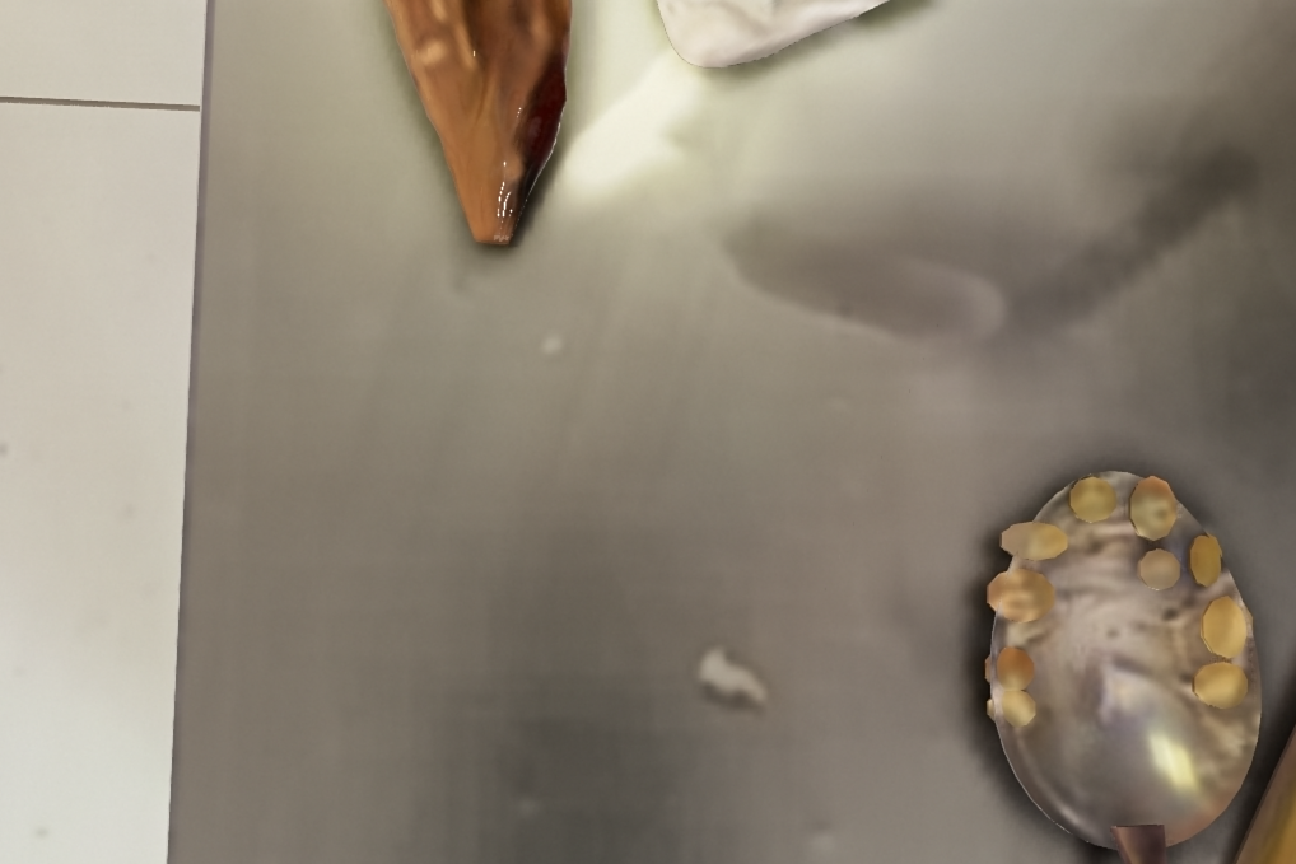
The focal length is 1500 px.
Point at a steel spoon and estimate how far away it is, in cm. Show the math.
Pixel: (1099, 601)
Edges: (1045, 504), (1195, 833)
Span in pixels = √((1195 - 1045)² + (833 - 504)²) = 362 px
True span ≈ 6.0 cm
Distance from the camera = focal length × true span / span in pixels = 1500 × 6.0 / 362 = 24.9 cm
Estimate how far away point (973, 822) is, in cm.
25.8
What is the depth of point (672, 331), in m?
0.261
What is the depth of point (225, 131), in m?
0.255
